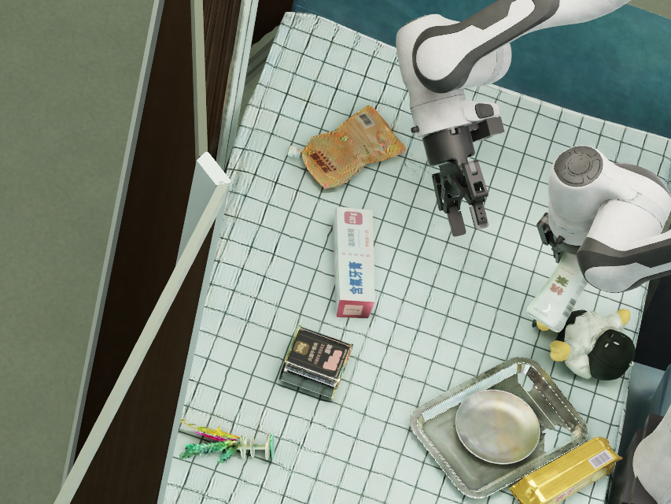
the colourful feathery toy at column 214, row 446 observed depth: 3.88 metres
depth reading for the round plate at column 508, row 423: 4.00 metres
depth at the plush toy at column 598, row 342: 4.05 metres
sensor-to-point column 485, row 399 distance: 4.01 metres
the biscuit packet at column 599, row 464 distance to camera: 3.94 metres
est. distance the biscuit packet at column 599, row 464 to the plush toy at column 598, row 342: 0.21 metres
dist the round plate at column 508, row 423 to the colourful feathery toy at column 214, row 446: 0.47 metres
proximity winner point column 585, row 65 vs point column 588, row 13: Point column 588, row 13
